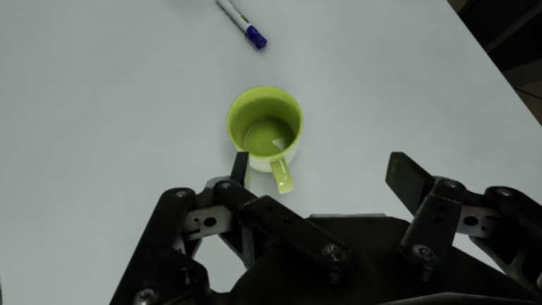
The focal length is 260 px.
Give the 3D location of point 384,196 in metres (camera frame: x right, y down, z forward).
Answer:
(0.155, 0.060, 0.351)

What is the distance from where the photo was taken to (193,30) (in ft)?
1.399

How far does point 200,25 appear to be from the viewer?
428 mm

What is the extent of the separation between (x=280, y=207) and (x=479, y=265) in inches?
2.43

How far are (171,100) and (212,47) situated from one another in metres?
0.109

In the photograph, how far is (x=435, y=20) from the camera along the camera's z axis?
413 mm

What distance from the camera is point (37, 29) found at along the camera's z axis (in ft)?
1.441

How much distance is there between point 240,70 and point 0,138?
382 millimetres

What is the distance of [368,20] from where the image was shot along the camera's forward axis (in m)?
0.418

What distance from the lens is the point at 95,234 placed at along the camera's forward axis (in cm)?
35.3

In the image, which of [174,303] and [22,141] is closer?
[174,303]

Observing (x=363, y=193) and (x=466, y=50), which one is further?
(x=466, y=50)

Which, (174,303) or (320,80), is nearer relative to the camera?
(174,303)

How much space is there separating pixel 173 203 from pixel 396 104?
0.371m

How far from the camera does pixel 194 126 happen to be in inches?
15.19

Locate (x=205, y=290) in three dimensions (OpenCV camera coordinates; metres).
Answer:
(-0.018, 0.037, 0.069)

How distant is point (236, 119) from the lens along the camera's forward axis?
12.33 inches
